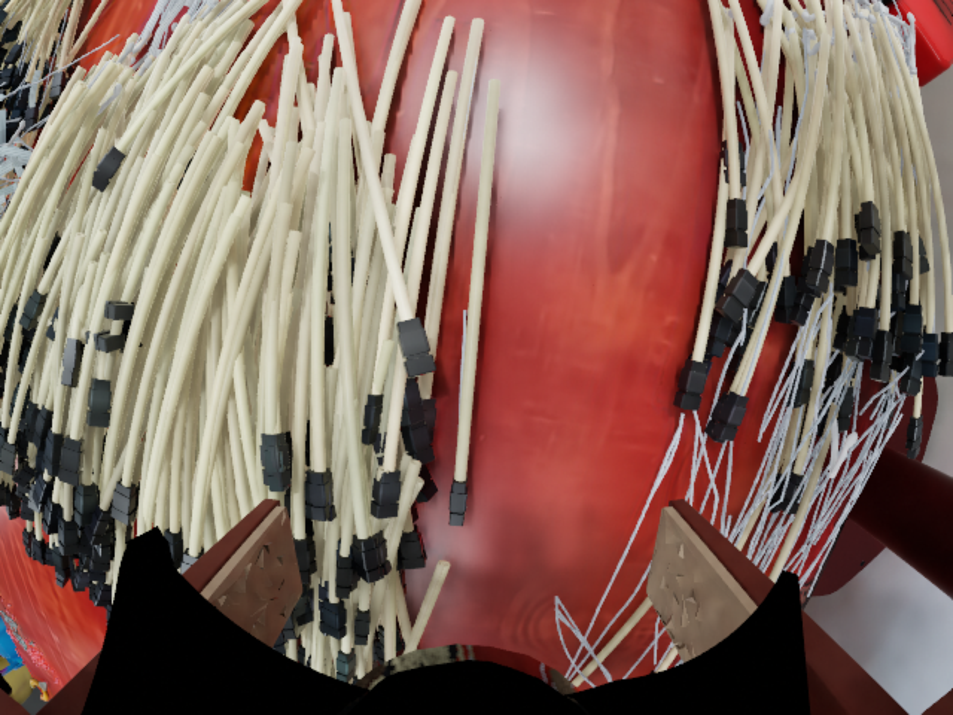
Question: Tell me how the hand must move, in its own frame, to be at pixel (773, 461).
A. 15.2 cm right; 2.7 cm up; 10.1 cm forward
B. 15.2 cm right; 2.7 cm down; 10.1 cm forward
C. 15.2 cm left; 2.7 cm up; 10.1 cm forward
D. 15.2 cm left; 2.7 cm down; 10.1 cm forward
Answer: B

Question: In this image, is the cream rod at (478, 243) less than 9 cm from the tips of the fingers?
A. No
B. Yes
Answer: A

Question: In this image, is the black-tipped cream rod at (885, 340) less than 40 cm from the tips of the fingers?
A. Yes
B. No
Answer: A

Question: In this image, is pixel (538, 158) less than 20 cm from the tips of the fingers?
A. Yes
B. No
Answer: A

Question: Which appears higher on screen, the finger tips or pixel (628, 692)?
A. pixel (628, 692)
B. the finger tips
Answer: B

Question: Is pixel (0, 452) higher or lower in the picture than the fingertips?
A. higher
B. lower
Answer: A

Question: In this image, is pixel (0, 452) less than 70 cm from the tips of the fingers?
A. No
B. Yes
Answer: B

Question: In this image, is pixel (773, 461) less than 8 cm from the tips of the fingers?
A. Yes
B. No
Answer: B

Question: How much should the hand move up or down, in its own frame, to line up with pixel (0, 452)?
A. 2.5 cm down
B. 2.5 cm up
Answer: A

